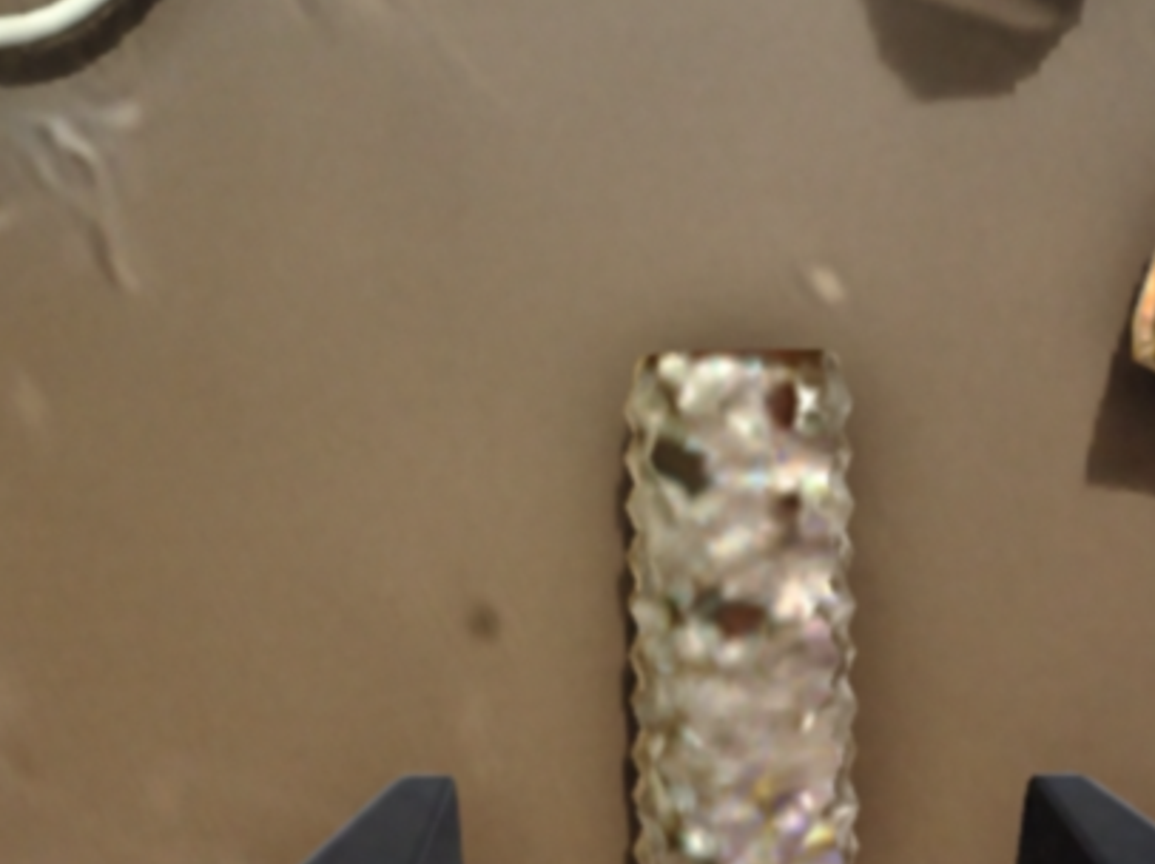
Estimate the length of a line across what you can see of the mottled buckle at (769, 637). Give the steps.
Physical size ≈ 1.3 cm
Edge pixels: (634, 639), (847, 636)
Size in the image = √((847 − 634)² + (639 − 636)²) = 213 px
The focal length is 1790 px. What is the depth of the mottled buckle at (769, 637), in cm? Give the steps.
Depth = focal length × physical size ÷ size in the image = 1790 × 1.3 ÷ 213 = 10.9 cm
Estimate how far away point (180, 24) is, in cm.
11.9
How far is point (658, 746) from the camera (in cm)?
11.0
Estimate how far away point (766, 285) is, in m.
0.121
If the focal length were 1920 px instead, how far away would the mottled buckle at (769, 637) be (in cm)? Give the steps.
Depth = focal length × physical size ÷ size in the image = 1920 × 1.3 ÷ 213 = 11.7 cm
